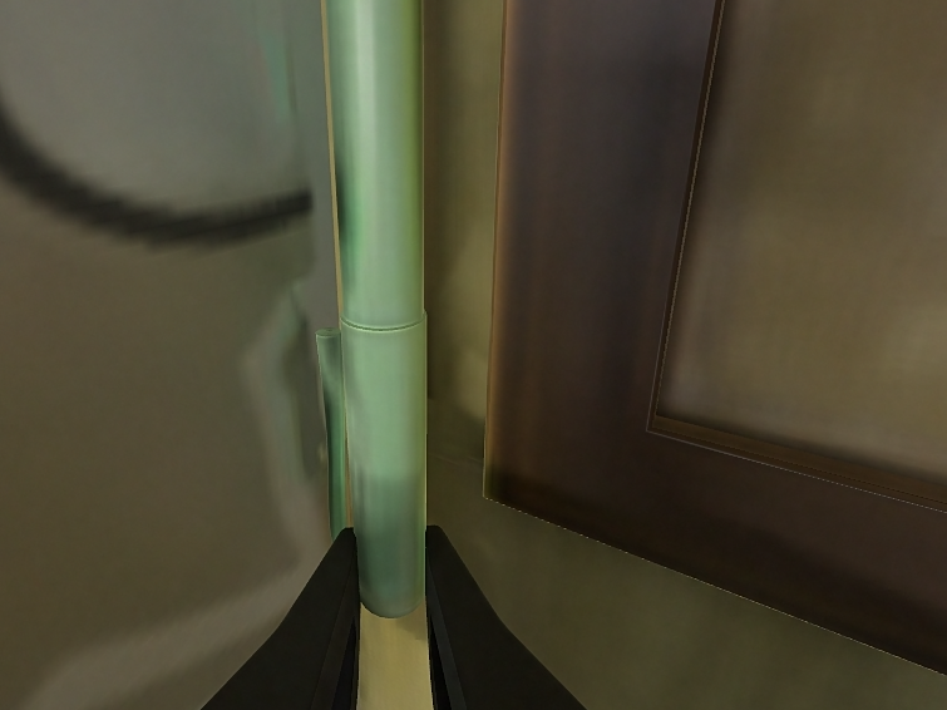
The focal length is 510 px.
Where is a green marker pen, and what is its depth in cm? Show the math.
Position in the image: (370, 74)
Opposite edges: (328, 71), (423, 69)
Size in the image = √((423 - 328)² + (71 - 69)²) = 95 px
Physical size ≈ 1.3 cm
Distance from the camera = focal length × physical size / size in the image = 510 × 1.3 / 95 = 7.0 cm
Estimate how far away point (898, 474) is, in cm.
6.4
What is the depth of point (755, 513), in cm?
7.0
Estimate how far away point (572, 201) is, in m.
0.071
